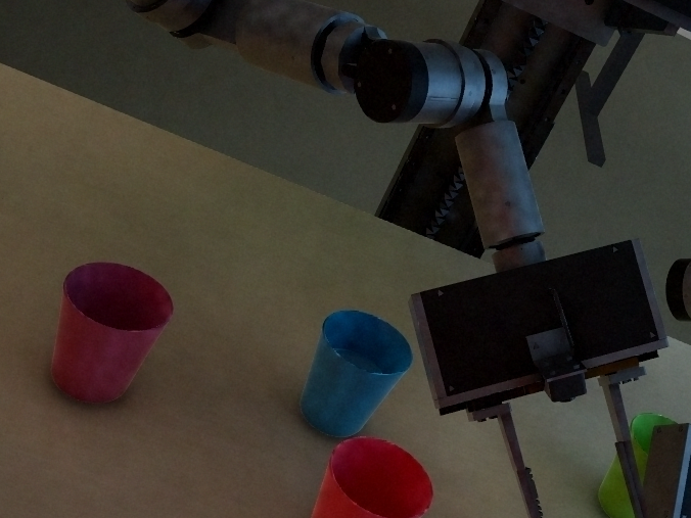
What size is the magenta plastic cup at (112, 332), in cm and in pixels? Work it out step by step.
Physical span ≈ 10.1 cm
Opposite edges: (102, 402), (123, 264)
Span in the image = √((123 - 102)² + (402 - 264)²) = 140 px
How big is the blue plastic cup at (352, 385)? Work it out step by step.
Physical span ≈ 10.2 cm
Opposite edges: (336, 436), (376, 316)
Span in the image = √((376 - 336)² + (436 - 316)²) = 126 px
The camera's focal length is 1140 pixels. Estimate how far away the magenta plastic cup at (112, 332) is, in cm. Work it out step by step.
Depth = focal length × physical span / span in the image = 1140 × 10.1 / 140 = 82.2 cm
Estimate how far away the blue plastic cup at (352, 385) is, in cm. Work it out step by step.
Depth = focal length × physical span / span in the image = 1140 × 10.2 / 126 = 92.3 cm
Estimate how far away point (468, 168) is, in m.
0.779
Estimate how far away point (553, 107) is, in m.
1.356
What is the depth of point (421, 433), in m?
0.977
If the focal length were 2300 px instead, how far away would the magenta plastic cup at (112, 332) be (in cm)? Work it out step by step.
Depth = focal length × physical span / span in the image = 2300 × 10.1 / 140 = 165.9 cm
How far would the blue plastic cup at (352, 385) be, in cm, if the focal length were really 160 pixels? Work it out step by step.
Depth = focal length × physical span / span in the image = 160 × 10.2 / 126 = 13.0 cm
